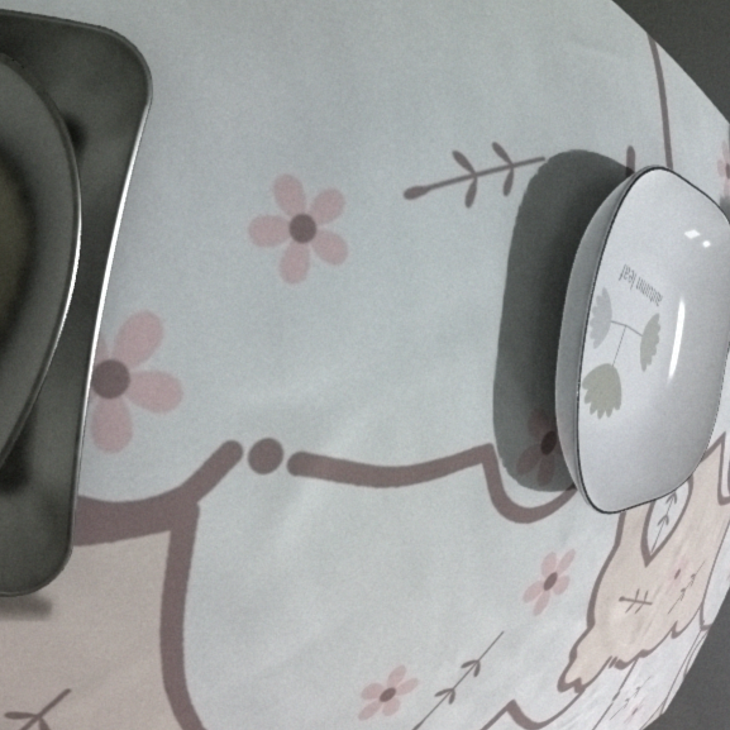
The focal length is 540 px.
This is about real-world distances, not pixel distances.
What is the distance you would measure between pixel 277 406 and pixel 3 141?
12.6cm

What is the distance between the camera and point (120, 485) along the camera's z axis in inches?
6.50

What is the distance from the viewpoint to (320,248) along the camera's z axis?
0.621 ft

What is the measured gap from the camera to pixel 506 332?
9.68 inches

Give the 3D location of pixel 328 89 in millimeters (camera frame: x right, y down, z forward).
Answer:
(-10, -99, 179)

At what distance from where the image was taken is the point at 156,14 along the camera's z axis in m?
0.143

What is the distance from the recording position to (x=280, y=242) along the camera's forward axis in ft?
0.593

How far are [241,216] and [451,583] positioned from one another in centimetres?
20.4

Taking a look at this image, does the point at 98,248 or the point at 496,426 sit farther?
the point at 496,426

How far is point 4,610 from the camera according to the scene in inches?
5.77

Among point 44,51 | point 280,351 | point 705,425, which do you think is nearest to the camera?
point 44,51

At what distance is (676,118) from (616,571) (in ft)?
1.074

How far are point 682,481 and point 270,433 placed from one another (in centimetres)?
27.1

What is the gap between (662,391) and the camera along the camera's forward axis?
32.7cm

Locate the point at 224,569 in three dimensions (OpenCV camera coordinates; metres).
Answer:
(-0.053, 0.078, 0.192)

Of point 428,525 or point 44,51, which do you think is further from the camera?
point 428,525

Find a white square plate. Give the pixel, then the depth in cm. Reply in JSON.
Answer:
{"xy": [634, 382], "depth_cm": 31.0}

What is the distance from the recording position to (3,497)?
0.424 feet
